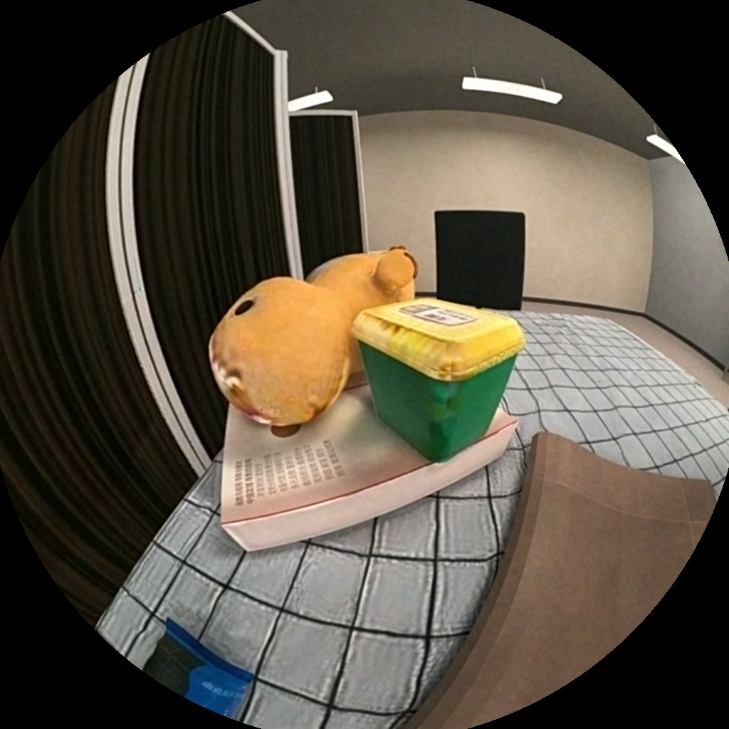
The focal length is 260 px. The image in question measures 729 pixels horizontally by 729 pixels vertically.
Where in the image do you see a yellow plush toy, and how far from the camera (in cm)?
[306, 343], 13.6 cm

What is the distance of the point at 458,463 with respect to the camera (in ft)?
0.496

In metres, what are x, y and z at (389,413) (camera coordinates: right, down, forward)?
(0.016, 0.031, 0.162)

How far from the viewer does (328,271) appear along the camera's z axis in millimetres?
188

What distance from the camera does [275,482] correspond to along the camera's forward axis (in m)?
0.133

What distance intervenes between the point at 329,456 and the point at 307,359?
0.061m

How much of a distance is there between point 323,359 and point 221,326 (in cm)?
6.4

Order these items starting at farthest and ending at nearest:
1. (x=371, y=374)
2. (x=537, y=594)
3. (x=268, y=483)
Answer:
(x=371, y=374) > (x=268, y=483) > (x=537, y=594)

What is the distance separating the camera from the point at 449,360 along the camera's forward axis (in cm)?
9.9

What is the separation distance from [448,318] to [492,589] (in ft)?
0.476

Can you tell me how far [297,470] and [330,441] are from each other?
3.2 cm

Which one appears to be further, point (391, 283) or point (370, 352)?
point (391, 283)

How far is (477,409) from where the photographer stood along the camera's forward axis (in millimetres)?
126

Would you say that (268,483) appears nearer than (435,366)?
No

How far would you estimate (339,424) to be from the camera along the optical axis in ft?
0.590

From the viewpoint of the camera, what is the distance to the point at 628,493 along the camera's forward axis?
0.106 meters

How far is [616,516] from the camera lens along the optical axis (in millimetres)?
95

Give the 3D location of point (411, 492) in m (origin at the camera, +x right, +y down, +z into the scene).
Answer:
(0.029, 0.079, 0.147)
